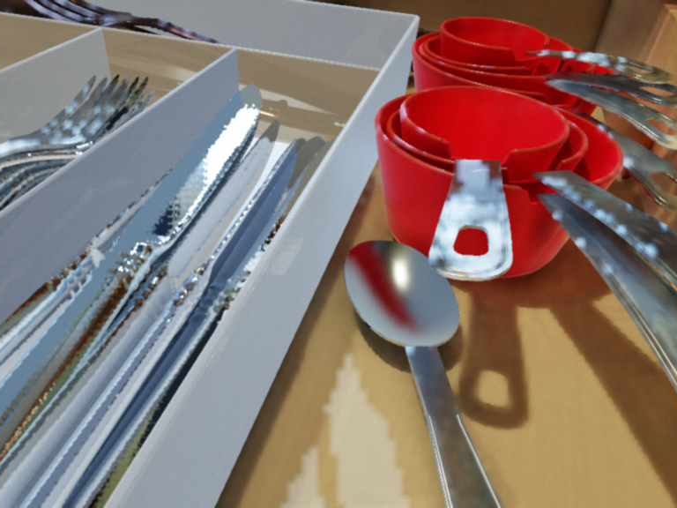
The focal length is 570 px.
Is it more than 60mm from the camera to the measuring cup at (626, 219)? (yes/no)
=> Yes
Is the metal spoon at (377, 294) less than 350mm from the camera? (yes/no)
=> Yes
For this image, determine the depth of the table knife at (218, 144).
=> 219mm
Depth to the red measuring cups at (519, 129), please.
=> 238mm
How far is the measuring cup at (626, 219) away from the red measuring cups at (519, 129)?
=> 95mm
Checking: how far is the point at (75, 369) from my camera right now?
=> 136mm
Say whether the point at (466, 129) is located less than 560mm from the camera that shot this. (yes/no)
=> Yes
Quick one: depth of the point at (329, 286)?
=> 201mm
